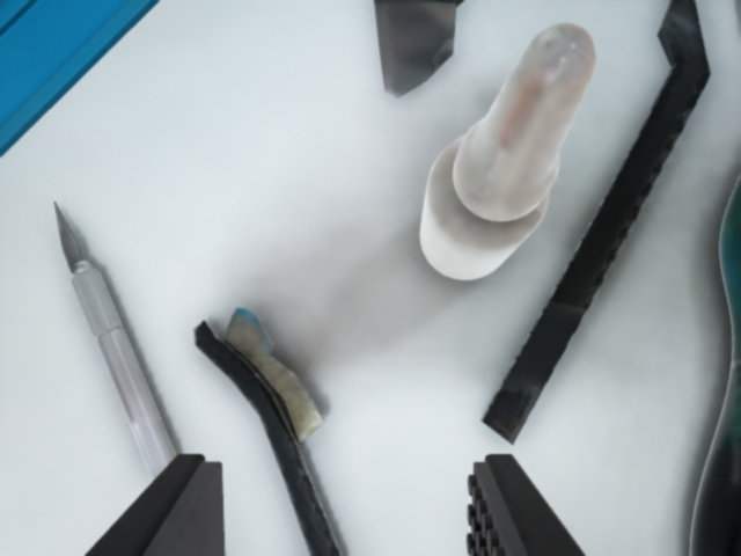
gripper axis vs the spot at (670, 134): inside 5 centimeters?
No.
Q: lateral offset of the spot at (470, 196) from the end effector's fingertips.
Right: 2.3 centimeters.
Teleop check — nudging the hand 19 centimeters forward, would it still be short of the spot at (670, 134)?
No.
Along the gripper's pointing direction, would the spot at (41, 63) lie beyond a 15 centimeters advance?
No.
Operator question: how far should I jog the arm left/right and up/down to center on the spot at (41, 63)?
Left: 9.9 centimeters and up: 9.2 centimeters.
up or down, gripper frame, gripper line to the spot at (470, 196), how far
Up: 5.1 centimeters.
